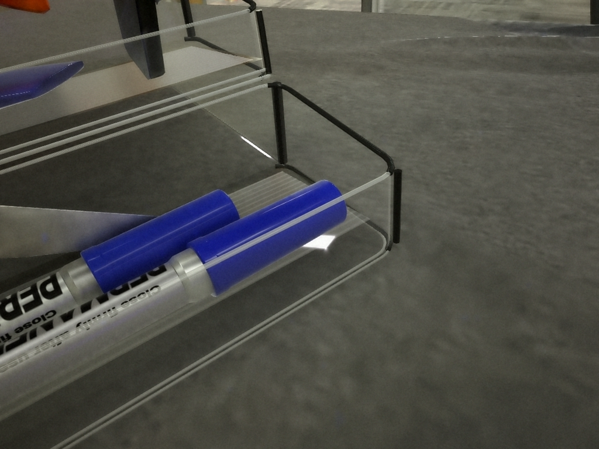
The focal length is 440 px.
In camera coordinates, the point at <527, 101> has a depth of 23.9 cm.
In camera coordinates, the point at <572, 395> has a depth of 10.9 cm.
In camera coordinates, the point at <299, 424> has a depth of 11.1 cm.
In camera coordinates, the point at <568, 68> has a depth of 27.1 cm.
